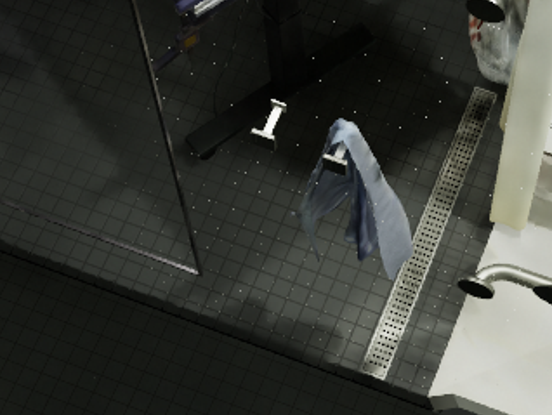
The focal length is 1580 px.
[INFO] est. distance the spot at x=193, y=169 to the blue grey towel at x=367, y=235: 0.98 meters
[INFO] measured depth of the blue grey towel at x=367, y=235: 3.67 meters
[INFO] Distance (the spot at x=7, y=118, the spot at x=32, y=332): 0.66 meters
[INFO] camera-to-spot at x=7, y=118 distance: 4.63 meters
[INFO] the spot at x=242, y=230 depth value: 4.44 meters
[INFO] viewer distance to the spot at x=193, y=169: 4.53 meters
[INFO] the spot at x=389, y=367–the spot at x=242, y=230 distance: 0.57 meters
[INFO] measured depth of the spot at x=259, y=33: 4.71 meters
